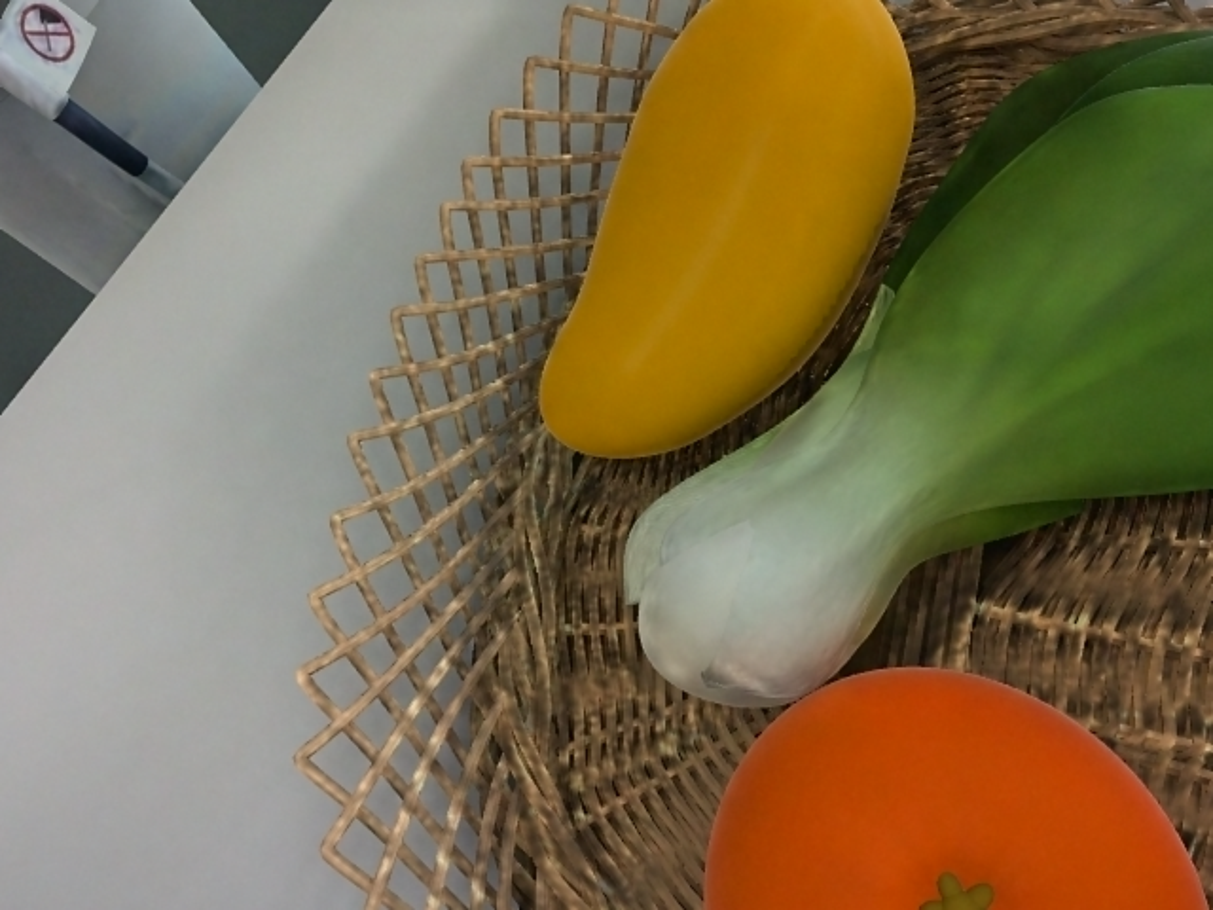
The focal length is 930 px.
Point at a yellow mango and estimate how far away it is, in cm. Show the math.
Pixel: (662, 308)
Edges: (612, 184), (862, 274)
Size in pixels = sqrt((862 - 612)^2 + (274 - 184)^2) = 266 px
True size: about 6.2 cm
Distance = focal length * true size / size in pixels = 930 * 6.2 / 266 = 21.7 cm
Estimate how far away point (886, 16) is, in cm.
21.5
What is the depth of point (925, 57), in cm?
26.1
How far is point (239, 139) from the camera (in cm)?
34.3
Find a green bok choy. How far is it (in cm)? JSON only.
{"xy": [1081, 264], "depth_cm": 17.7}
